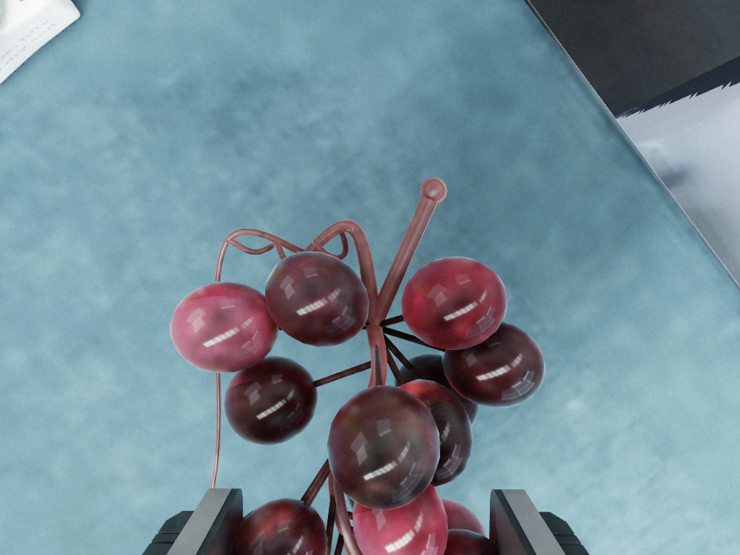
**Based on this photo, what's the distance between the red grapes located at (276,394) and pixel (299,452), in centimeters? Digits only.**
11.2

**Tell me which of pixel (380,185) and the red grapes located at (276,394) sits nearer to the lens.**
red grapes located at (276,394)

**Checking: how far is pixel (379,272) from my camera right now, in centimeters? Digits only.**
24.3

**i need the depth for pixel (299,452)
Use centimeters. Digits only.**
24.5

**Need depth of pixel (92,214) from the camera. Use centimeters. Digits only.**
23.9

